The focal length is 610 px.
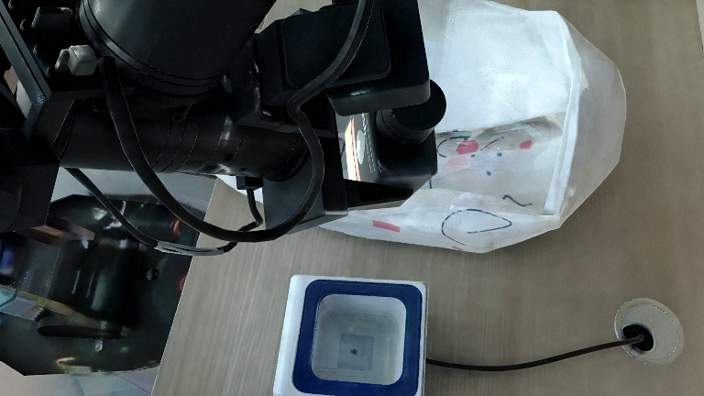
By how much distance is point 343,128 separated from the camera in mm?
591

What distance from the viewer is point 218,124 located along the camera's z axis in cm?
25.9

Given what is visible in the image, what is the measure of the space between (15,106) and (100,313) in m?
0.883

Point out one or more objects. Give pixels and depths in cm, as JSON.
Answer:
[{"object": "black scanner cable", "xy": [490, 368], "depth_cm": 48.3}]

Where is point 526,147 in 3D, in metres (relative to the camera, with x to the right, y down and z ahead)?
(0.166, -0.048, 0.577)

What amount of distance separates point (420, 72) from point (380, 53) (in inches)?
0.67

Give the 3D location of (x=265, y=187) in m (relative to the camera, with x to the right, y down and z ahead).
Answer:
(-0.046, -0.006, 0.323)

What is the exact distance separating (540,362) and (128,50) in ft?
1.301

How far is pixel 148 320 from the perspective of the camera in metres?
1.072

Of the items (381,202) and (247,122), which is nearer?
(247,122)

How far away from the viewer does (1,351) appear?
1.040 meters

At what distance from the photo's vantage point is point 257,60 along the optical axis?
0.246 meters

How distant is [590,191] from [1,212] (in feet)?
1.452

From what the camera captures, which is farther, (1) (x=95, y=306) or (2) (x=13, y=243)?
(2) (x=13, y=243)

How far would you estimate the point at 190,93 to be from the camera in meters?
0.222

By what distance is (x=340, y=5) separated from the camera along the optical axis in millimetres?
243

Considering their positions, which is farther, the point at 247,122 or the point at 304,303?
the point at 304,303

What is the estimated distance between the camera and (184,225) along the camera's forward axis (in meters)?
1.155
